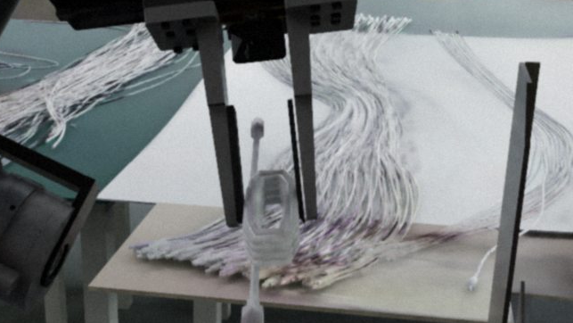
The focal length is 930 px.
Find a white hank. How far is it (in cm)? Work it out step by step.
Location: (271, 243)
Edges: (243, 237), (299, 239)
Size in pixels = sqrt((299 - 243)^2 + (239 - 237)^2) = 56 px
Physical size ≈ 2.0 cm
Depth = focal length * physical size / size in pixels = 930 * 2.0 / 56 = 33.2 cm
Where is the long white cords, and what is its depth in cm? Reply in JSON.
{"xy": [378, 93], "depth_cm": 171.0}
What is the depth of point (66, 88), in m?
1.718
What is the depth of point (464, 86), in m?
1.784
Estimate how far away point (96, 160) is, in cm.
133.8
